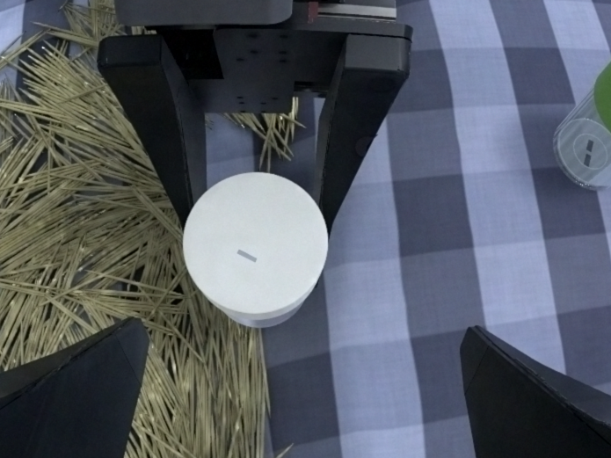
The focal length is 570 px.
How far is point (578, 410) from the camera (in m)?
0.085
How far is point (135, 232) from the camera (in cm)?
30.1
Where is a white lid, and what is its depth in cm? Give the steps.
Position in the image: (262, 236)
Opposite edges: (204, 193), (307, 296)
Apparent size = sqrt((307 - 204)^2 + (296 - 193)^2) = 146 px
Actual size ≈ 5.1 cm
Distance = focal length * actual size / apparent size = 570 * 5.1 / 146 = 19.9 cm
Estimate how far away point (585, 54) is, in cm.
31.6
